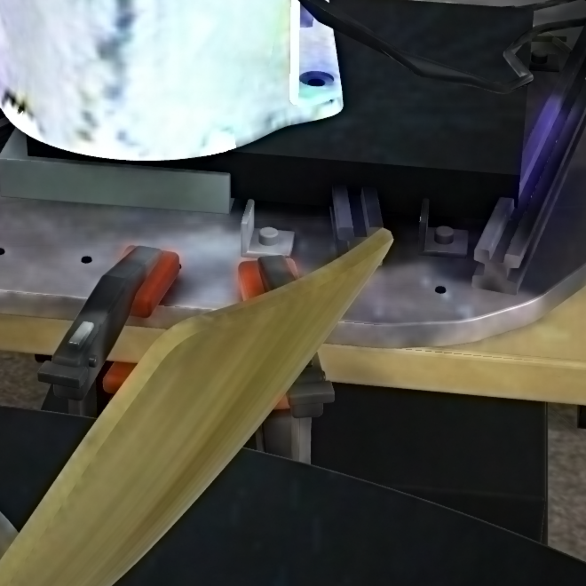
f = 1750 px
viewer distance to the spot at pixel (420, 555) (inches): 23.6
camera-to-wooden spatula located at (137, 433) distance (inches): 10.0
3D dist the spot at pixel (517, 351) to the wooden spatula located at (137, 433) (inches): 20.0
